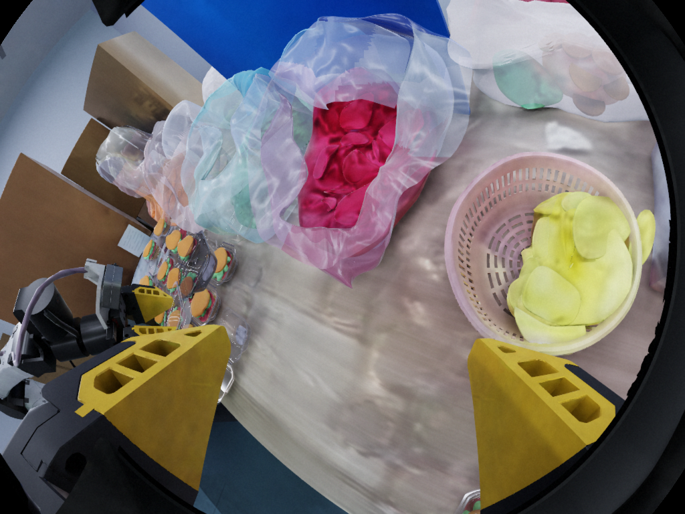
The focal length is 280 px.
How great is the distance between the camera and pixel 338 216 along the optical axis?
1.218 ft

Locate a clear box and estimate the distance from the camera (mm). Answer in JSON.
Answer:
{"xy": [201, 268], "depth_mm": 353}

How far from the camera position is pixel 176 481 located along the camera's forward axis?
0.179 feet

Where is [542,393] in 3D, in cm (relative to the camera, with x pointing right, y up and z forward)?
(5.1, -3.5, 5.2)

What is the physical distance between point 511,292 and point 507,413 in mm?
220

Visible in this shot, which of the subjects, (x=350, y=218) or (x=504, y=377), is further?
(x=350, y=218)

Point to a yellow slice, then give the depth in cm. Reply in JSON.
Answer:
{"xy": [558, 298], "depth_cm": 20.5}

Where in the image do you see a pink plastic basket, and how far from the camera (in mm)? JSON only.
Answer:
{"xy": [480, 273], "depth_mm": 291}

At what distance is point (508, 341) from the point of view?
0.192 m

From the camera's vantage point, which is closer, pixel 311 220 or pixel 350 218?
pixel 350 218

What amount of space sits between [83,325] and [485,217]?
0.531 metres

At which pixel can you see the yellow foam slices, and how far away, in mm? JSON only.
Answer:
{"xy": [591, 227], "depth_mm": 192}

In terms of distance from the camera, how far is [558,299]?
0.204 meters

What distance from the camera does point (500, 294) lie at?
0.274 m

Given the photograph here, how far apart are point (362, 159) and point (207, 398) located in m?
0.368

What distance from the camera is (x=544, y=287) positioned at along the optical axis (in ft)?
0.718

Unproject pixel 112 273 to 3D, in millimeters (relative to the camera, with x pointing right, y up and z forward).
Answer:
(-270, -19, 246)

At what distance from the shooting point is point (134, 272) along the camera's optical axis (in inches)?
31.22

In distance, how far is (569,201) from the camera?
22.2 centimetres

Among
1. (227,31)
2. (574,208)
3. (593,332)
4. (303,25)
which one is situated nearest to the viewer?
(593,332)

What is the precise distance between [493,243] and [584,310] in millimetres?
140
